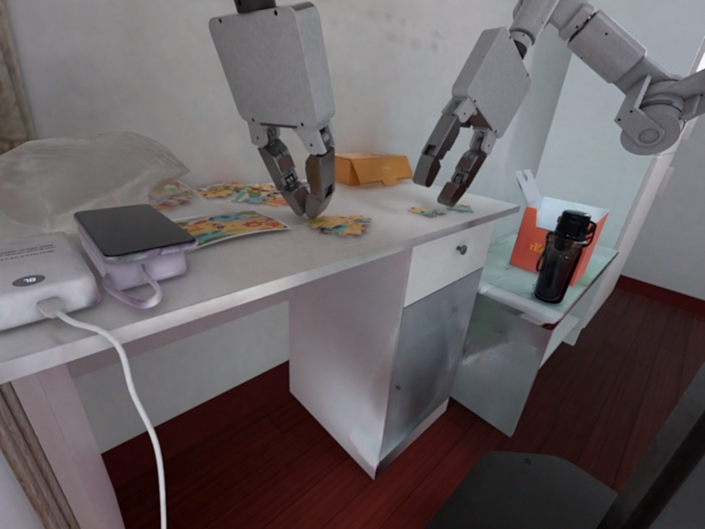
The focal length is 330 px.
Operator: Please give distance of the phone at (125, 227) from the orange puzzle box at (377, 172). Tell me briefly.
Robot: 24.8 inches or so.
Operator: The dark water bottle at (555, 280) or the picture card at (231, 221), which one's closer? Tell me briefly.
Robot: The picture card is nearer.
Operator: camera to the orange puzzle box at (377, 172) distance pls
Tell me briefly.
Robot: Maybe 34.4 inches.
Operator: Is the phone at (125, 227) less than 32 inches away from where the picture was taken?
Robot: Yes
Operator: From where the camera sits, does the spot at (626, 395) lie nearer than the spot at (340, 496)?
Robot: No
